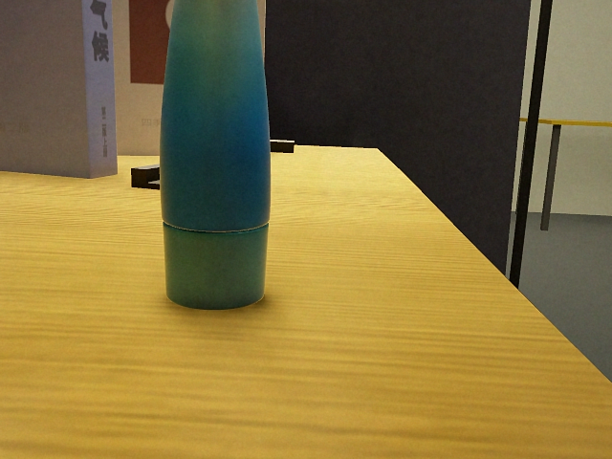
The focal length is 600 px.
Estimate depth: the point at column 146, row 123.
Answer:
roughly 612 mm
the depth at the point at column 231, row 95?
Answer:
roughly 163 mm
Compare the depth of the point at column 67, row 89 and the point at column 144, row 141; which is closer to the camera?
Answer:
the point at column 67, row 89
Tell me how much more distant the point at column 121, row 54 is than the point at column 32, row 20.
Answer:
roughly 165 mm
Give me the range from the camera to the point at column 65, row 140.
Answer:
roughly 438 mm
Not the pixel distance, the real one: how far is the point at column 121, row 54 from the point at column 32, row 20?
Answer:
roughly 167 mm
